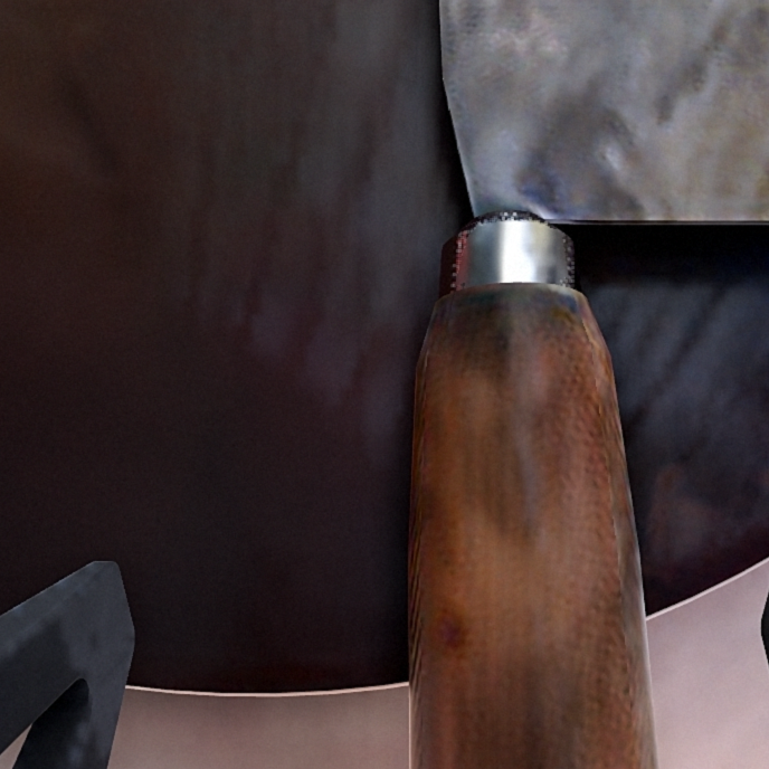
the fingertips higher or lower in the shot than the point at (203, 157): Lower.
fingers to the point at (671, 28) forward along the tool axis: 0.083 m.
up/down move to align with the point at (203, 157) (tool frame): 0.036 m up.
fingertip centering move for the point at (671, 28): 0.041 m to the right, 0.058 m up.
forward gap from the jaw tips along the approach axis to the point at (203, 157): 0.080 m.
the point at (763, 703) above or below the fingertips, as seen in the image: Below.
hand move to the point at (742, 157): 0.051 m to the right, 0.039 m up, 0.066 m forward.
